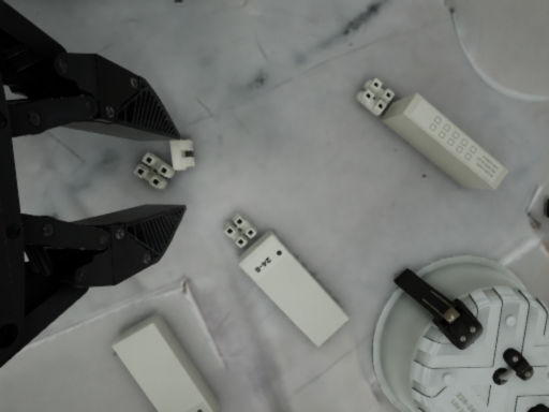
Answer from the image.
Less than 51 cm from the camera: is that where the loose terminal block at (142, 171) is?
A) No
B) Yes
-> B
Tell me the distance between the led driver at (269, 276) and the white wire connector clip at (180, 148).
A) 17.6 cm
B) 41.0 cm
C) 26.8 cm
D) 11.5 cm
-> D
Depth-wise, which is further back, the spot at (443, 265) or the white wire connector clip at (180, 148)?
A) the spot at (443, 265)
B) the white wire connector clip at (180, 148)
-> A
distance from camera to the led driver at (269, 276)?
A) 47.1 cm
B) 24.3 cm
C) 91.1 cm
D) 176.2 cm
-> B
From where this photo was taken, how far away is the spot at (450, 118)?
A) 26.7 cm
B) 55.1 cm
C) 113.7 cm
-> A
